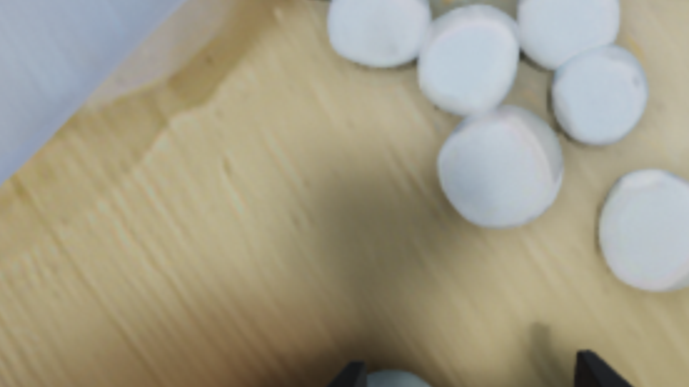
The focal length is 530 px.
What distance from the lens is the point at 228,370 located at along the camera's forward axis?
0.146 metres

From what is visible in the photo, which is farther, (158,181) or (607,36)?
(158,181)

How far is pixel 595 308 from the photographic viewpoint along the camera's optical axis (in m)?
0.122

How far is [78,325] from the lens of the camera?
0.154 m

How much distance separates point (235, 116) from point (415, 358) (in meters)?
0.075

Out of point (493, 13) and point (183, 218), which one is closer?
point (493, 13)

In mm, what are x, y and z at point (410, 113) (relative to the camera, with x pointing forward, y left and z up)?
(130, -17, 20)

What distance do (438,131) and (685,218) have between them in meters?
0.063

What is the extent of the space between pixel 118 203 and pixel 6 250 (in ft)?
0.101

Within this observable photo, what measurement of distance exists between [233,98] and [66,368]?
79 mm

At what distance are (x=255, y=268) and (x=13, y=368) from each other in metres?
0.065

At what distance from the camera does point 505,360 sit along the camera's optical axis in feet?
0.422

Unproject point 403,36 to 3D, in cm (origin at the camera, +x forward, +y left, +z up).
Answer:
(12.2, -1.4, 3.7)

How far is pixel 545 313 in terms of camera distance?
126mm

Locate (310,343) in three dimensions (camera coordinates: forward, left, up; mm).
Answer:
(140, 6, -36)

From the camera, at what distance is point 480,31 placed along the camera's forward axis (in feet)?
0.385

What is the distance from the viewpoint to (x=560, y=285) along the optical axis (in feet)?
0.407

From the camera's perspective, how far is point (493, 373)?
0.130m

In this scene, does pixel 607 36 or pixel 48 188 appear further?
pixel 48 188

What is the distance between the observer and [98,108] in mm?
149

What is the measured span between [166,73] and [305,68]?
36mm
